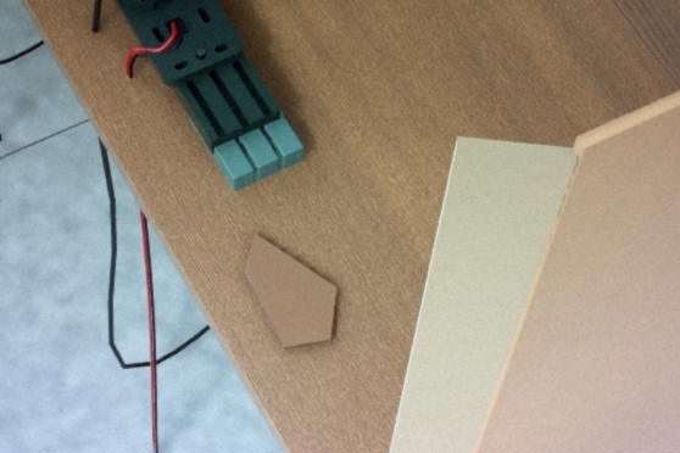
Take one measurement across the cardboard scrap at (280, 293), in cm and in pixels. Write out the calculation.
Actual span ≈ 4.9 cm
Edge pixels: (261, 303), (317, 275)
Span in the image = √((317 − 261)² + (303 − 275)²) = 63 px
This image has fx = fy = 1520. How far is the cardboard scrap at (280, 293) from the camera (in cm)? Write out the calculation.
Distance from the camera = focal length × actual span ÷ span in the image = 1520 × 4.9 ÷ 63 = 118.2 cm
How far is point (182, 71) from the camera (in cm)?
118.0
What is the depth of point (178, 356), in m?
1.906
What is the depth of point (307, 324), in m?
1.122
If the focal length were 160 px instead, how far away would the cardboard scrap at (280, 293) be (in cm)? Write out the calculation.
Distance from the camera = focal length × actual span ÷ span in the image = 160 × 4.9 ÷ 63 = 12.4 cm
